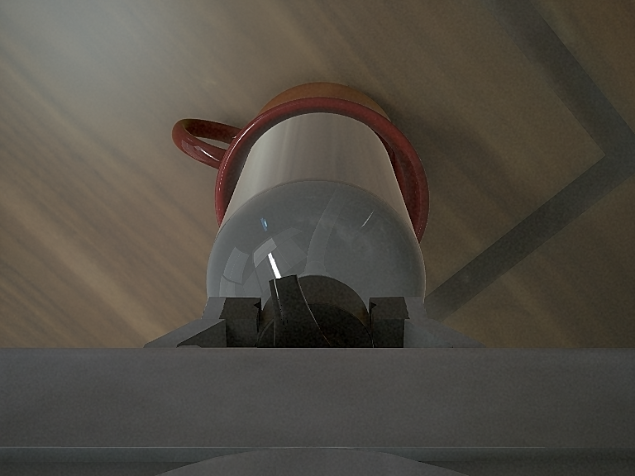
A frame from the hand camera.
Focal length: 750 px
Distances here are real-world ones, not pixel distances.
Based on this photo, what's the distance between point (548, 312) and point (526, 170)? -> About 8.5 cm.
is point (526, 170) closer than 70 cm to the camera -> yes
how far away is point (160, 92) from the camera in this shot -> Close to 38.2 cm.
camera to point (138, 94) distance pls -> I'd say 38.3 cm.
